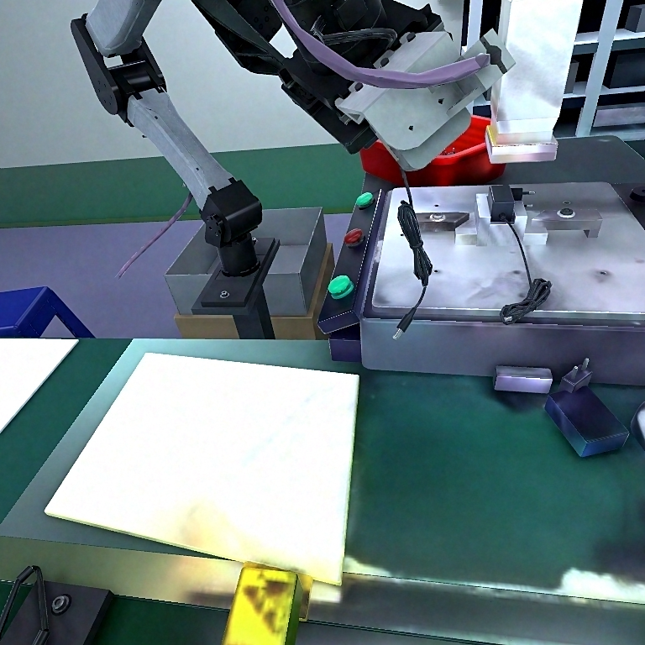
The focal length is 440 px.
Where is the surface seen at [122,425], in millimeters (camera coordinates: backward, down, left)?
(-531, 125, 243)

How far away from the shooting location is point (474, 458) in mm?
450

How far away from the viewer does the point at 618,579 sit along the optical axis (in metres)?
0.352

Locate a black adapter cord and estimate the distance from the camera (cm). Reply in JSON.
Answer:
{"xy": [517, 308], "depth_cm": 46.1}

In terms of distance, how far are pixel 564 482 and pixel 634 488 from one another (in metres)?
0.059

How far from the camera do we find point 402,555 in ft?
1.263

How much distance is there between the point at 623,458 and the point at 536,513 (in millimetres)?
114

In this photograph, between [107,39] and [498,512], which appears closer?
[498,512]

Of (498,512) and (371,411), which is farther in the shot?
(371,411)

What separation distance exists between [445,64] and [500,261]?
0.374m

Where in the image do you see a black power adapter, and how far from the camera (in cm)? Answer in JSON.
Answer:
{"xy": [500, 212], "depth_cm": 56.5}

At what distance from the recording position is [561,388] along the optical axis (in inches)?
18.65

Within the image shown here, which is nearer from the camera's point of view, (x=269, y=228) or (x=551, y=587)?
(x=551, y=587)

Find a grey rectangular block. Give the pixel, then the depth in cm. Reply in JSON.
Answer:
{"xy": [526, 380], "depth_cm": 49.3}

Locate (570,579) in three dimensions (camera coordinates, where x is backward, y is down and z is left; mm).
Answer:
(-355, 209, -202)

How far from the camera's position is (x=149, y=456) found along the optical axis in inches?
19.32

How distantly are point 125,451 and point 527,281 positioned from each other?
1.665 feet

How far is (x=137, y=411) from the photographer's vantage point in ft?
1.789

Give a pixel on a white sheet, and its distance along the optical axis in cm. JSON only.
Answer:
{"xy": [256, 500], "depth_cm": 43.4}

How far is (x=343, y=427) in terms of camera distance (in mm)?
490

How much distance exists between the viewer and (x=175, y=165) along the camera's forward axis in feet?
2.285
